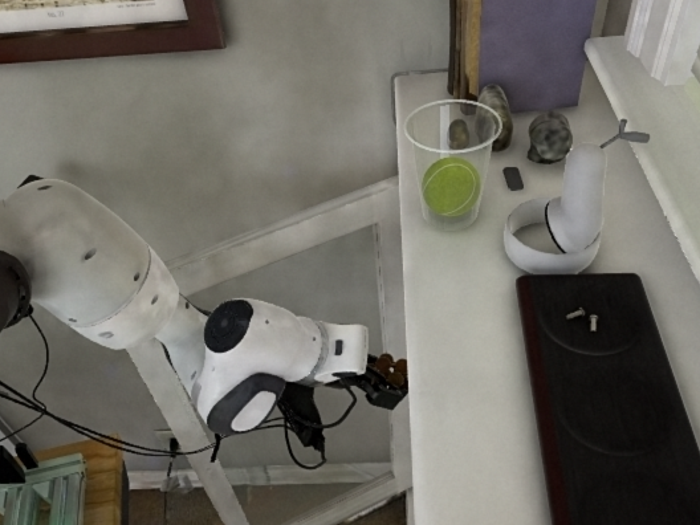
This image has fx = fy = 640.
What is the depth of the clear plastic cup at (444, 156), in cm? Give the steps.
Real size ≈ 12.7 cm
Opposite edges: (426, 221), (460, 99)
Size in pixels = √((460 − 426)² + (221 − 99)²) = 127 px
Distance = focal length × real size / size in pixels = 640 × 12.7 / 127 = 64.0 cm
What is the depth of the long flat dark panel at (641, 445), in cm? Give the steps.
Real size ≈ 11.5 cm
Opposite edges: (542, 460), (695, 437)
Size in pixels = √((695 − 542)² + (460 − 437)²) = 155 px
Distance = focal length × real size / size in pixels = 640 × 11.5 / 155 = 47.5 cm
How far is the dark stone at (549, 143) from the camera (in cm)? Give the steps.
Real size ≈ 5.7 cm
Opposite edges: (548, 164), (552, 112)
Size in pixels = √((552 − 548)² + (164 − 112)²) = 52 px
Distance = focal length × real size / size in pixels = 640 × 5.7 / 52 = 70.2 cm
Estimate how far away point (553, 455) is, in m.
0.48
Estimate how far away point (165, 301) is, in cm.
62.7
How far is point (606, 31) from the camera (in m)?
0.86
